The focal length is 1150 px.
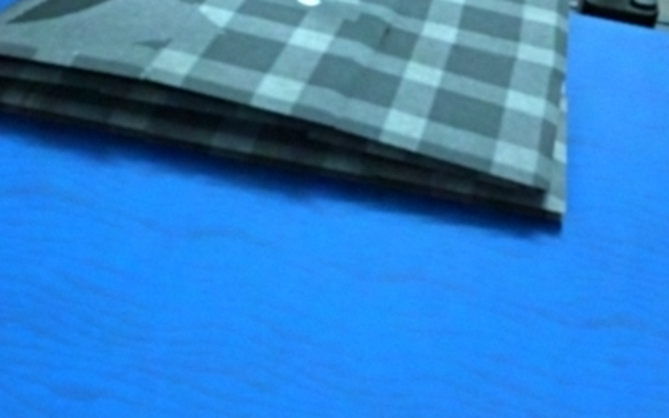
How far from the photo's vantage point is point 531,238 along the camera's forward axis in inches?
15.33

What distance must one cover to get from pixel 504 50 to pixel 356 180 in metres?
0.104

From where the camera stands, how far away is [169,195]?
1.264ft

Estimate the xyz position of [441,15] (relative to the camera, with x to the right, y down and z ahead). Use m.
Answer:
(0.045, -0.082, 0.482)

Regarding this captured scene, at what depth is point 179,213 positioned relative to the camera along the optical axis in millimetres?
378

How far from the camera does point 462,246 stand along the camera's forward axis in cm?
38.1

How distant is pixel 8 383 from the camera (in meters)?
0.306

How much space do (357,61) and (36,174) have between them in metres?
0.125

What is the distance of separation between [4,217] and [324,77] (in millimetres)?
123

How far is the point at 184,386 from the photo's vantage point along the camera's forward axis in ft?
1.027

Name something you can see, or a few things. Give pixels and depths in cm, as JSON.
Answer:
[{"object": "shirt", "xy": [425, 65], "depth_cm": 44.1}]

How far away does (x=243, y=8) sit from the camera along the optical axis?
0.449 meters

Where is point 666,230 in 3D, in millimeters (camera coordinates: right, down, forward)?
(115, 7, 403)

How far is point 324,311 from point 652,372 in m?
0.098

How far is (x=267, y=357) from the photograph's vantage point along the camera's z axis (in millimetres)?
326
